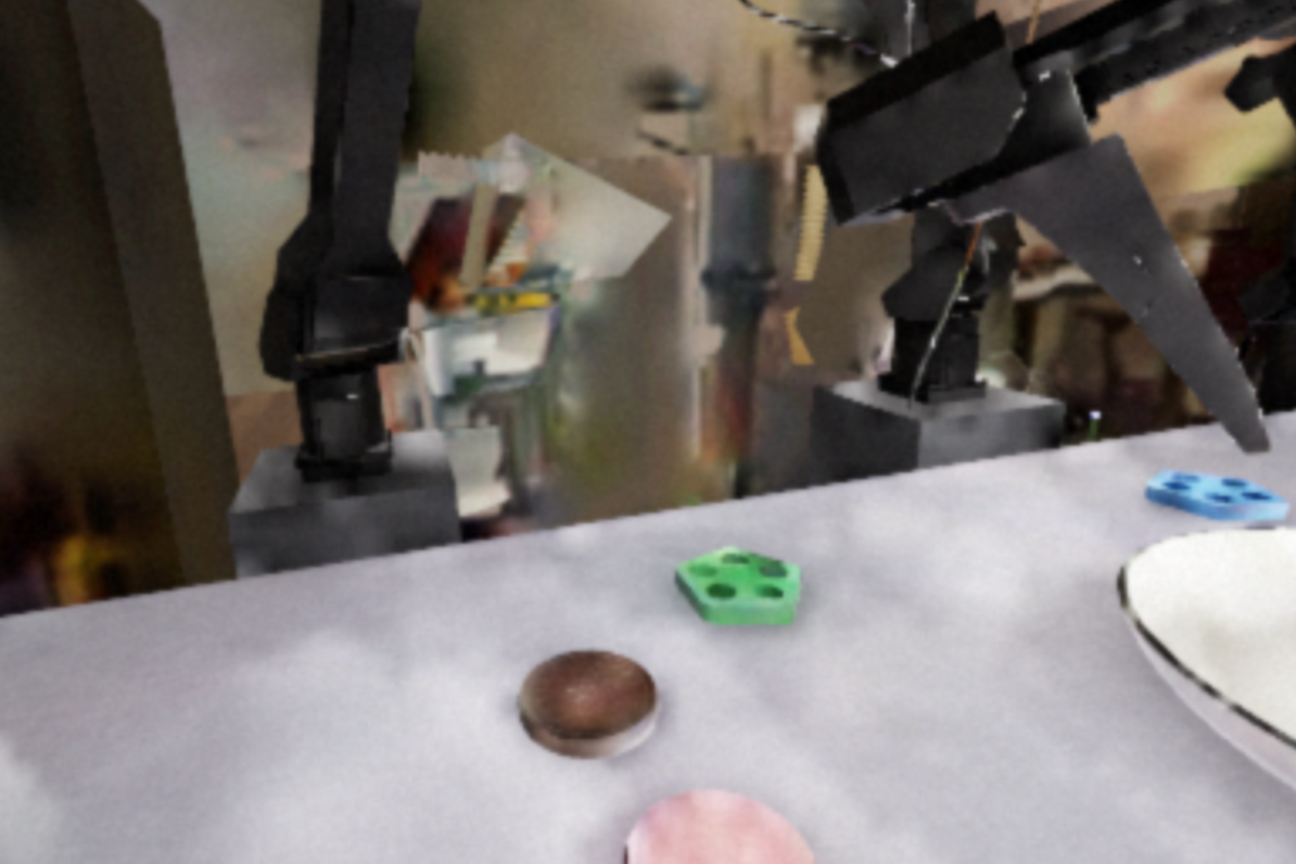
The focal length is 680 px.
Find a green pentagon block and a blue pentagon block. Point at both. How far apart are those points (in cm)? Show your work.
Green pentagon block: at (730, 582), depth ≈ 28.7 cm
Blue pentagon block: at (1216, 497), depth ≈ 34.8 cm
Offset across the image ≈ 26.4 cm
Depth offset = 34.8 - 28.7 = 6.1 cm
Total distance = sqrt(offset across the image^2 + depth offset^2) = sqrt(26.4^2 + 6.1^2) = 27.1 cm
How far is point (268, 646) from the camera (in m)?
0.272
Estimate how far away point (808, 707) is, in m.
0.223
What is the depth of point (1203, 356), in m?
0.136
